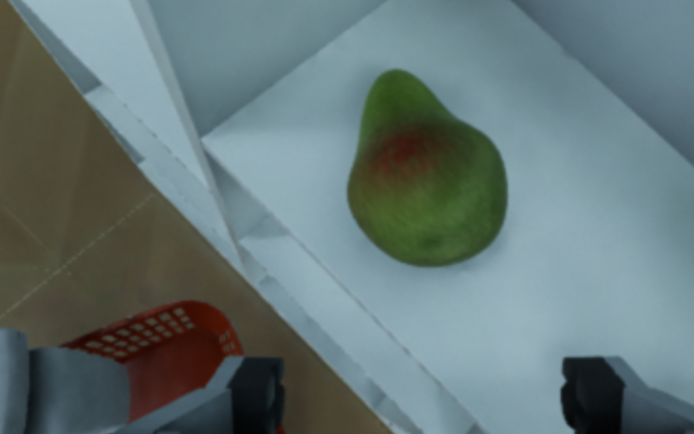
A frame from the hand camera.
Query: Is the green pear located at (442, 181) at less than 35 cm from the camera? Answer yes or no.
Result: Yes
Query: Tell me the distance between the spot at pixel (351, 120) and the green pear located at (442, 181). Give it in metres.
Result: 0.086
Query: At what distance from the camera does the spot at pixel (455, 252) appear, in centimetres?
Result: 18.1
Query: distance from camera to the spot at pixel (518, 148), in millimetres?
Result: 250
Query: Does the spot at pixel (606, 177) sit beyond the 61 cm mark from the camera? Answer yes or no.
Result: No
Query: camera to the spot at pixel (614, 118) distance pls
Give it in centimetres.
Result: 26.3
